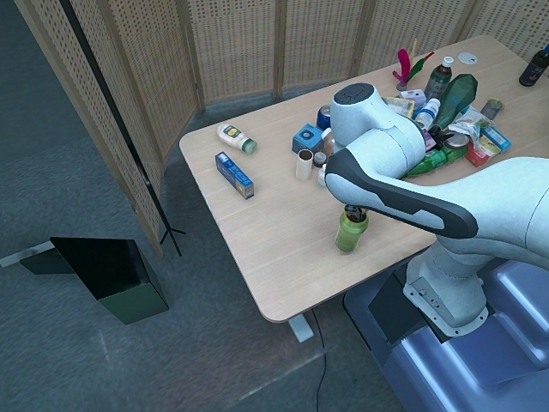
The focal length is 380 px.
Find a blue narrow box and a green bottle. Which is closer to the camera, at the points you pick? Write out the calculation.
Blue narrow box: at (241, 178), depth ≈ 109.9 cm
Green bottle: at (350, 243), depth ≈ 98.0 cm
Comparison: 98.0 < 109.9
Answer: green bottle
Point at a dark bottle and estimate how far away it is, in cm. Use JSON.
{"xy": [441, 80], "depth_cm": 122.3}
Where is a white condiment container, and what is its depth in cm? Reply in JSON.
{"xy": [230, 134], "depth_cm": 122.3}
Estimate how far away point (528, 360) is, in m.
0.974
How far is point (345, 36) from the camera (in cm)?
216.0
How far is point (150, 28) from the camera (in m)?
1.585
